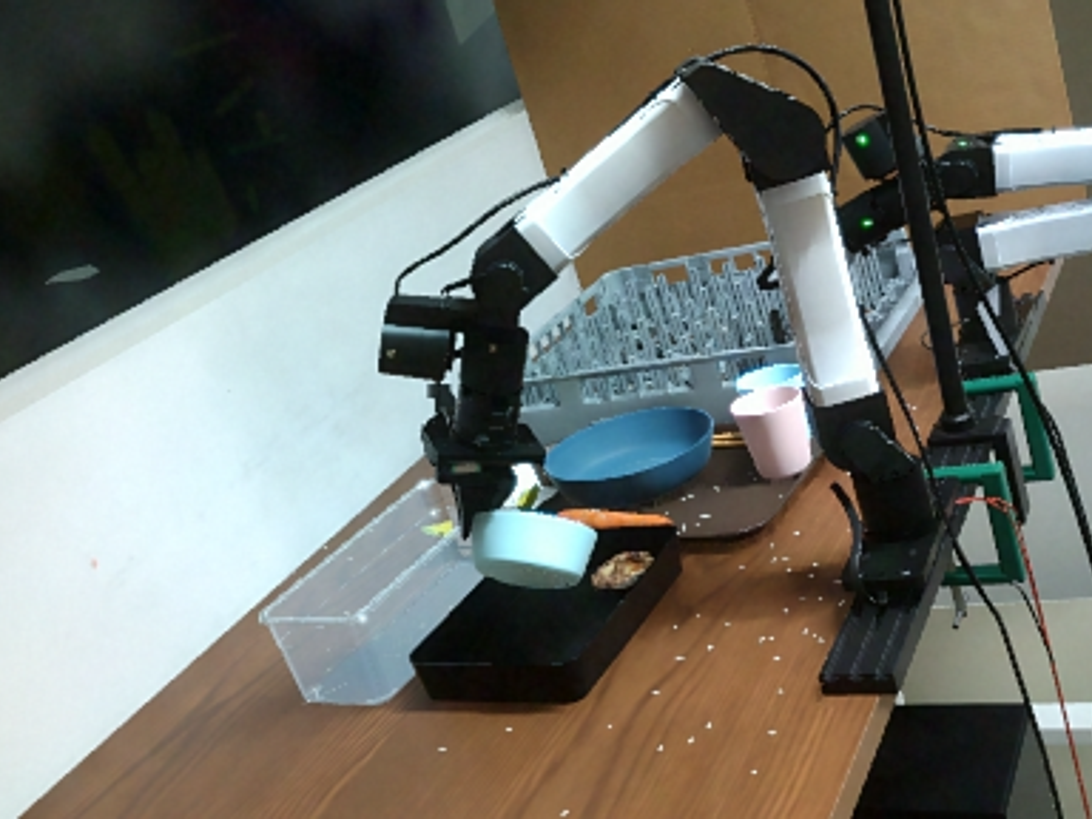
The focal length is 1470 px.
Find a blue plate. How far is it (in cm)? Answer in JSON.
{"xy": [615, 450], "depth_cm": 179.0}
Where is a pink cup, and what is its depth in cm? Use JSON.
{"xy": [777, 459], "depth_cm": 157.1}
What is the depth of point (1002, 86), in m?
2.10
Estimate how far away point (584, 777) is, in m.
1.17
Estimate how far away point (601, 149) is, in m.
1.22
